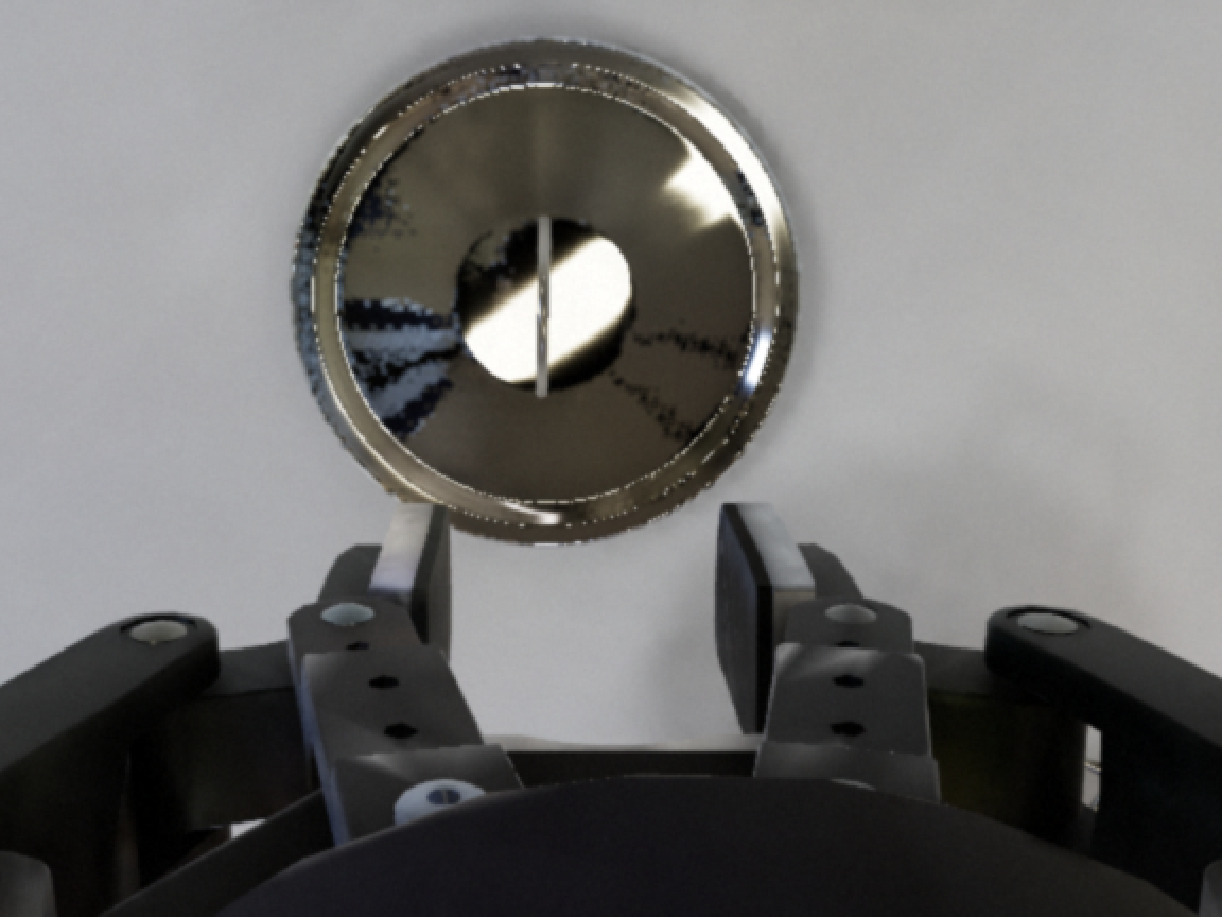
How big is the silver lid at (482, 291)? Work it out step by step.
Real span: about 10.1 cm
Edges: (288, 291), (801, 291)
Span in pixels = 801 - 288 = 513 px
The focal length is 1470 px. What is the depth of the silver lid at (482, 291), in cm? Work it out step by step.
Distance = focal length * real span / span in pixels = 1470 * 10.1 / 513 = 28.9 cm
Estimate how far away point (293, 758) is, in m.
0.145
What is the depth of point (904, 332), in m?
0.292
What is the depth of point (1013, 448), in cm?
29.7
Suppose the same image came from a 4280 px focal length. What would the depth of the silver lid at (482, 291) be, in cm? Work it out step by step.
Distance = focal length * real span / span in pixels = 4280 * 10.1 / 513 = 84.3 cm
